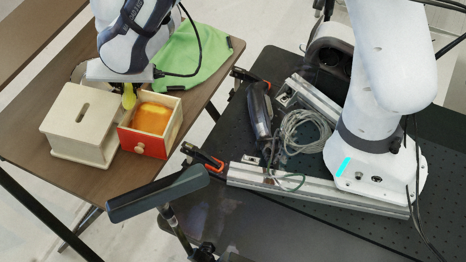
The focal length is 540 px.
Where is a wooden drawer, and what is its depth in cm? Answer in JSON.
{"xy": [136, 138], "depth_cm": 125.3}
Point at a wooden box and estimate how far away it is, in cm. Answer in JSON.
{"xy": [84, 129], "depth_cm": 121.2}
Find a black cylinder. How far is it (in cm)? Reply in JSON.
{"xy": [254, 95], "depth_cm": 129.6}
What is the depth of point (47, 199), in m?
2.01
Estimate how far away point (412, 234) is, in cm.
113.7
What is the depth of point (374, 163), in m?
1.07
